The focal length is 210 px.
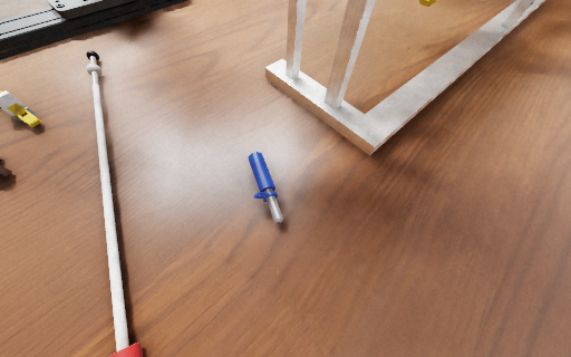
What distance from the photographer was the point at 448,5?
1.377ft

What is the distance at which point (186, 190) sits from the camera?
0.190 m

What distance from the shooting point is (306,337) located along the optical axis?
139 mm

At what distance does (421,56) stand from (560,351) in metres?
0.354

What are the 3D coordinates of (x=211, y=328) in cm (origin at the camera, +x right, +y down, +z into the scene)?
(-5.0, 10.1, 13.9)

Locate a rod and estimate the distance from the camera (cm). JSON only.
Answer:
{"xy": [113, 254], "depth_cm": 15.0}

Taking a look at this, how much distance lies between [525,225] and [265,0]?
0.507m

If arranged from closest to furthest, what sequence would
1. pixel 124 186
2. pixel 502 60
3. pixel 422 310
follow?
pixel 422 310 → pixel 124 186 → pixel 502 60

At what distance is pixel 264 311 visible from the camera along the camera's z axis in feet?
0.476

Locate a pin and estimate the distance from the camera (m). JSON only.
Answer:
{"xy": [267, 183], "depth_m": 0.180}

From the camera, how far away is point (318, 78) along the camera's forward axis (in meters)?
0.281

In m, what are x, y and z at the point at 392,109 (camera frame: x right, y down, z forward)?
(0.119, -0.077, 0.232)

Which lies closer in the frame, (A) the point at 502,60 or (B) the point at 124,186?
(B) the point at 124,186

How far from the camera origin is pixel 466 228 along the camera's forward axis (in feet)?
0.596

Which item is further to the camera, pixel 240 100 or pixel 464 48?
pixel 464 48

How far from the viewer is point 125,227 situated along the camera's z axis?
0.562ft

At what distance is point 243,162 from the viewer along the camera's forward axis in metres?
0.208

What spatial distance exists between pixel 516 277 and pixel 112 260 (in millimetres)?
305

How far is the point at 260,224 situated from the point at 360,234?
85 mm
